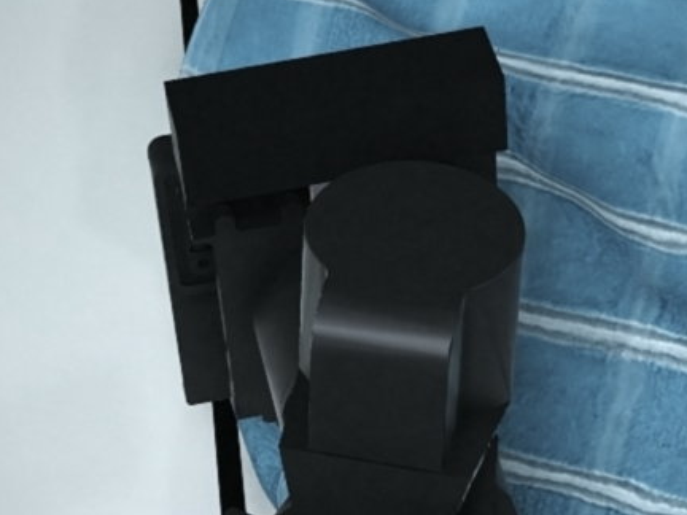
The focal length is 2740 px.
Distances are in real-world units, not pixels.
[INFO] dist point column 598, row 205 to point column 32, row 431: 22.2 cm
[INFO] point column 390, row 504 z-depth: 70.6 cm
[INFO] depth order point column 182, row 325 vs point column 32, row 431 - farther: point column 32, row 431
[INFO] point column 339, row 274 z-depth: 68.7 cm
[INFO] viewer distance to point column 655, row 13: 105.2 cm
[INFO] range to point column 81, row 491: 96.5 cm
